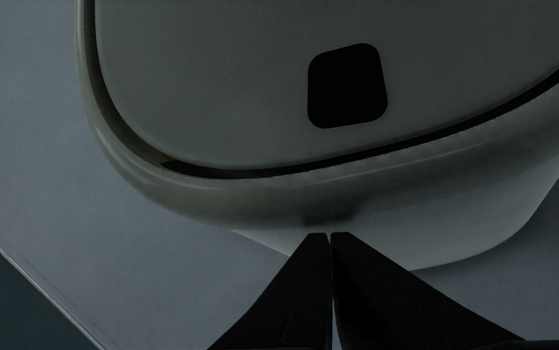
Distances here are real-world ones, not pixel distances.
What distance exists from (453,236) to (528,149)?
0.067 m

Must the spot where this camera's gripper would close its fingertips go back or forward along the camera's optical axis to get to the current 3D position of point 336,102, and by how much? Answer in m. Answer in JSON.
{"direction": "back", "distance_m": 0.020}

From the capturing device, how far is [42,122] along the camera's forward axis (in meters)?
0.307

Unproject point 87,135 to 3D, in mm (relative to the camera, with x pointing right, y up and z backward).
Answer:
(-111, 23, -292)

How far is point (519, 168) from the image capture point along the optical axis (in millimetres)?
92

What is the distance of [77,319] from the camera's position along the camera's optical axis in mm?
255

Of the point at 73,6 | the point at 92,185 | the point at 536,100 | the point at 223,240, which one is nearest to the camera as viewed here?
the point at 536,100

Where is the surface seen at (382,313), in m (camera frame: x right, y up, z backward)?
(0.015, -0.020, -0.072)

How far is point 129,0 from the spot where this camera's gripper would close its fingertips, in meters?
0.076

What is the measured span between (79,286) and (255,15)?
204mm

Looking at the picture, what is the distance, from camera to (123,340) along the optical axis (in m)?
0.243

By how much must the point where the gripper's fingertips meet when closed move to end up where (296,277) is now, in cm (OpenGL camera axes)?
(-0.8, 0.1, 2.9)

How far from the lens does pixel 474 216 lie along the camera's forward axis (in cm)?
12.8

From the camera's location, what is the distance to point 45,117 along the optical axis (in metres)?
0.308

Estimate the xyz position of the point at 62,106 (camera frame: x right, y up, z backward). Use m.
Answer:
(-0.131, 0.041, -0.306)

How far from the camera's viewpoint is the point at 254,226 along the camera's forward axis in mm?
105

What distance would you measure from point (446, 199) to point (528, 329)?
0.116m

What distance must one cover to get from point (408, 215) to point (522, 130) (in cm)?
3.6

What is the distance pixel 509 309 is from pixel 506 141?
134 millimetres

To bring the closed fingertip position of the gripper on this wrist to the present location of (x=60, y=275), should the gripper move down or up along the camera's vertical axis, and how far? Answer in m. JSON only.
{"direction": "down", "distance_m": 0.035}

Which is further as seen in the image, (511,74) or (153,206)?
(153,206)

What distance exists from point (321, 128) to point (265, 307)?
0.036 m

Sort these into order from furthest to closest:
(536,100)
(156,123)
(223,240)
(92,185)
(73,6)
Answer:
(73,6) > (92,185) > (223,240) > (156,123) > (536,100)

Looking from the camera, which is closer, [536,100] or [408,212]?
[536,100]

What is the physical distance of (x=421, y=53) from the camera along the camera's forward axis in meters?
0.093

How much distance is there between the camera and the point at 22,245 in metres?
0.282

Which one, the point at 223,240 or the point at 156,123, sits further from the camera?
the point at 223,240
